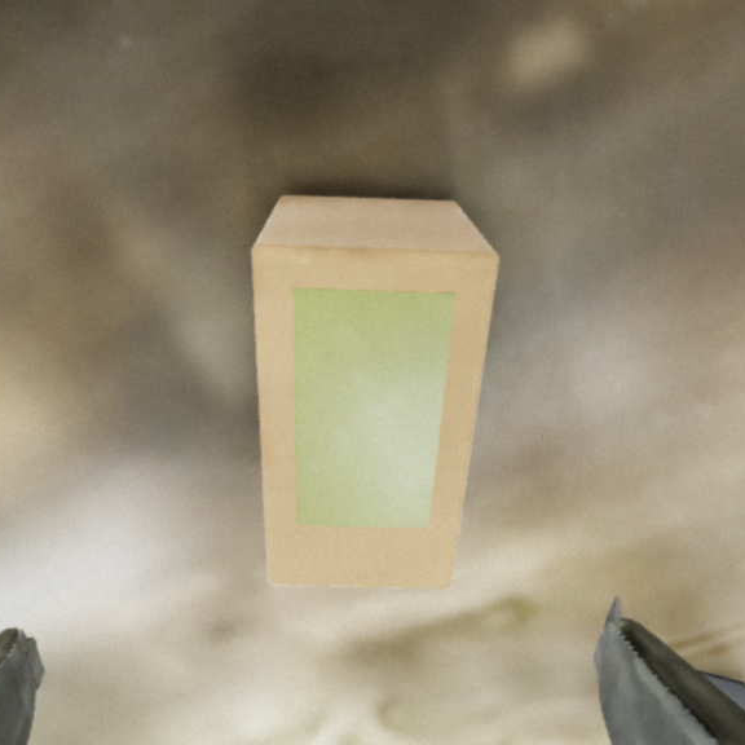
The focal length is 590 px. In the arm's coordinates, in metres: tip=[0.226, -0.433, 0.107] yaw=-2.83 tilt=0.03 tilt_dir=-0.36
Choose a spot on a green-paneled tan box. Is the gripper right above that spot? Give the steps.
Green-paneled tan box: at (351, 453)
Spot straight below the gripper: (338, 417)
Offset right in the image ≈ 0.005 m
Offset up in the image ≈ -0.012 m
Image right, in the arm's axes = (cos(yaw), sin(yaw)) = (cos(-2.83), sin(-2.83)) = (-0.952, -0.307)
Image up, in the arm's axes = (-sin(yaw), cos(yaw)) = (0.307, -0.952)
Move = offset right · image right + offset up · image up = 0.005 · (-0.952, -0.307) + (-0.012) · (0.307, -0.952) = (-0.008, 0.010) m
Goal = tip + move = (0.226, -0.433) + (-0.008, 0.010) = (0.218, -0.423) m
Distance to move = √((-0.008)² + 0.010²) = 0.013 m
Lined up (within 0.02 m)? 0.013 < 0.02, so yes
